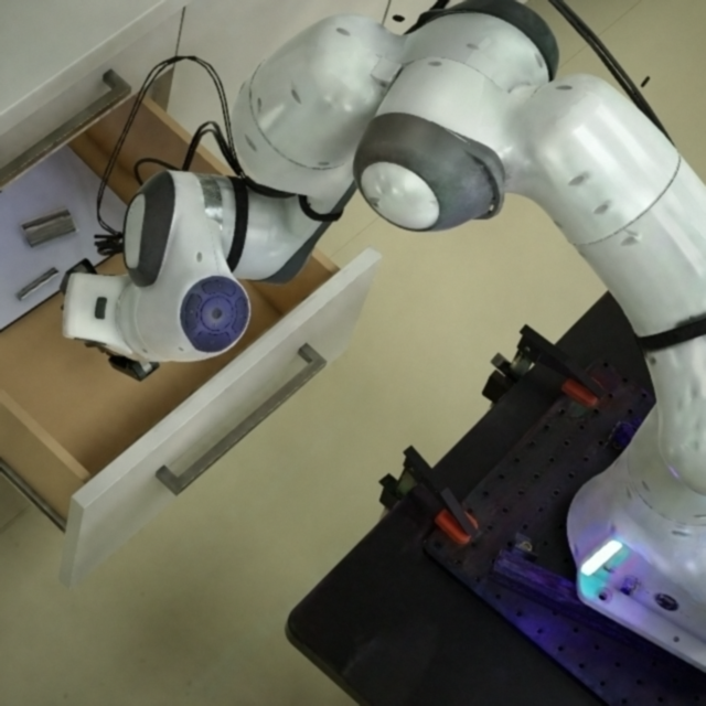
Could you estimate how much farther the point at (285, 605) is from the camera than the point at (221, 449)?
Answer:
approx. 0.54 meters
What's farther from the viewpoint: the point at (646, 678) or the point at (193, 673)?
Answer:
the point at (193, 673)
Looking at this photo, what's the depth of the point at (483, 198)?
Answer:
approx. 1.52 meters
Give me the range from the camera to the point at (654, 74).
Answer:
approx. 3.25 meters
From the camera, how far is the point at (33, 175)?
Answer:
approx. 2.37 meters
